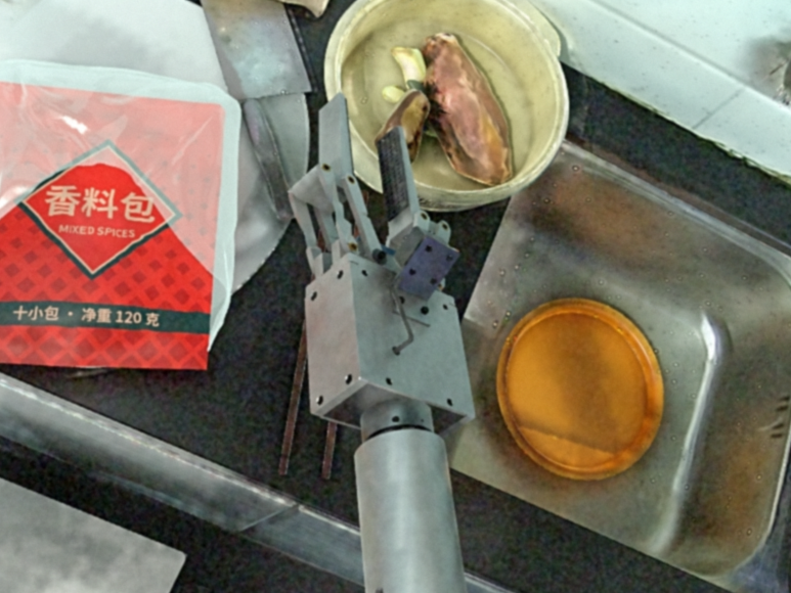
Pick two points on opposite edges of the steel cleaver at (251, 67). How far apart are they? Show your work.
Real size ≈ 7.0 cm
Edge pixels: (224, 77), (299, 52)
Apparent size = sqrt((299 - 224)^2 + (77 - 52)^2) = 79 px
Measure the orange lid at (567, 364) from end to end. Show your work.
Real size ≈ 19.8 cm
Edge pixels: (538, 306), (621, 472)
Apparent size = sqrt((621 - 538)^2 + (472 - 306)^2) = 186 px
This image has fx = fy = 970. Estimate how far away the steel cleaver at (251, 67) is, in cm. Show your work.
Distance = focal length * real size / apparent size = 970 * 7.0 / 79 = 85.9 cm
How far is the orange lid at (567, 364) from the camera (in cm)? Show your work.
Distance = focal length * real size / apparent size = 970 * 19.8 / 186 = 103.3 cm
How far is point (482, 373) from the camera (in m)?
1.044
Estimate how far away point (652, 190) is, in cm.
99.6
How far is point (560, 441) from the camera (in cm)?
103.9
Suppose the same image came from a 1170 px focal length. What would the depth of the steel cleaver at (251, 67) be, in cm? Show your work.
Distance = focal length * real size / apparent size = 1170 * 7.0 / 79 = 103.7 cm
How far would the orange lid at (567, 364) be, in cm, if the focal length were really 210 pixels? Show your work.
Distance = focal length * real size / apparent size = 210 * 19.8 / 186 = 22.4 cm
